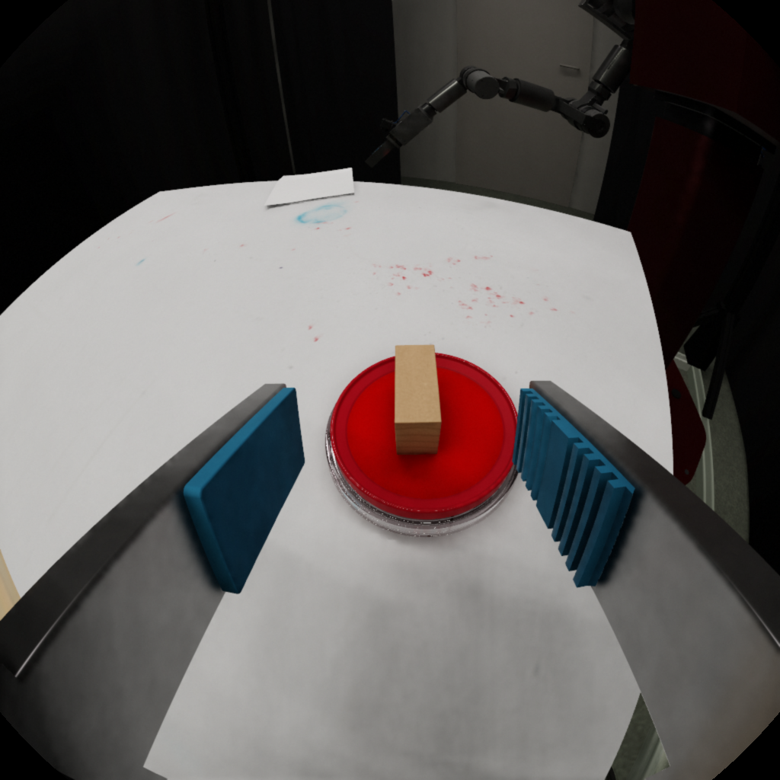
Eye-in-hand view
In the plane perpendicular to the gripper's axis, the tool must move to align with point (374, 318) by 1.9 cm to the left and 1.3 cm up.
The alignment correction needed for point (89, 284) in the gripper frame is 36.7 cm to the left and 6.5 cm up.
The fingertips would draw even with the wooden block stamp after a forward move of 2.2 cm.
Straight-line range from the fingertips to point (615, 397): 12.8 cm.
I need to move sideways to line up with the wooden block stamp, and the move is 0.4 cm to the right.
